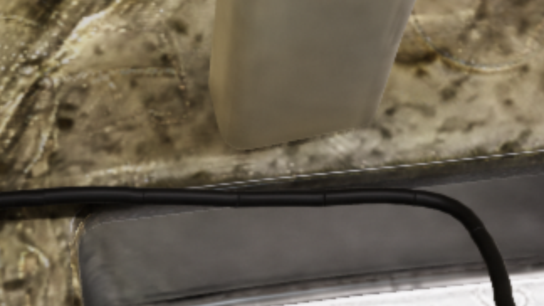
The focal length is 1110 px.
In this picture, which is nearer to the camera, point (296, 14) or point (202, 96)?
point (296, 14)

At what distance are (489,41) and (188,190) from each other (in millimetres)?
143

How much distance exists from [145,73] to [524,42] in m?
0.157

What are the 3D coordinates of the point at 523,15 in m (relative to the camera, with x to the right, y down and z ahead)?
(0.105, -0.057, 0.468)

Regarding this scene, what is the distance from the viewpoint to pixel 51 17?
448 millimetres

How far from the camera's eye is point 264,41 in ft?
1.158

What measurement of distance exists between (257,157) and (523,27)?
0.127m

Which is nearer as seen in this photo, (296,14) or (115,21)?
(296,14)

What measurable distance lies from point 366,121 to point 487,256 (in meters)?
0.071

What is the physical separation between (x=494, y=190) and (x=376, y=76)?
0.107 meters

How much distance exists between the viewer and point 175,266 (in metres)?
0.508

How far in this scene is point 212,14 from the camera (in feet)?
1.494

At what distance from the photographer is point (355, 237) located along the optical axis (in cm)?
51.2

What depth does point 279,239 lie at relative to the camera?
1.634ft

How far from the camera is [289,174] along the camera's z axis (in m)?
0.428

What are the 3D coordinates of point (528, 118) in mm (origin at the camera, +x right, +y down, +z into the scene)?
(102, -14, 448)

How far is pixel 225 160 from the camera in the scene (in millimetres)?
428

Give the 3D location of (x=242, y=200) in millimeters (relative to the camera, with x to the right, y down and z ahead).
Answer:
(-11, 18, 417)

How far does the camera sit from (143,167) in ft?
1.391

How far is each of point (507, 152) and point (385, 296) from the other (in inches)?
5.98
